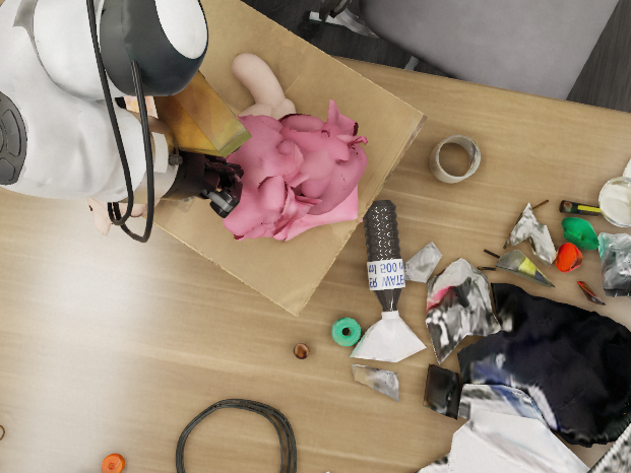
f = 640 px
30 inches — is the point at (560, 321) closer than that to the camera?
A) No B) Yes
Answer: A
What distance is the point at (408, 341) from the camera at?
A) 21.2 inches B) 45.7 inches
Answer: B
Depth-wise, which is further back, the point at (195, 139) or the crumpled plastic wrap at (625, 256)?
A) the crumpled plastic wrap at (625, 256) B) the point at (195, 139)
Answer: A
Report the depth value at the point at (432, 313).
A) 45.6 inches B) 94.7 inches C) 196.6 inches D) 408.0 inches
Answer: A
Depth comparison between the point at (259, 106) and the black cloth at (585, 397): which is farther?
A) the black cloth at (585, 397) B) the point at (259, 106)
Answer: A
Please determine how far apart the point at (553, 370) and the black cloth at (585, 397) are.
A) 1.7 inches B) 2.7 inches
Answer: B
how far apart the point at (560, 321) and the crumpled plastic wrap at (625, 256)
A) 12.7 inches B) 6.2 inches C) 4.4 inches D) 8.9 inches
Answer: B
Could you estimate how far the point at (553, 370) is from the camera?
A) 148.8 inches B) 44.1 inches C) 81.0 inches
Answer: B
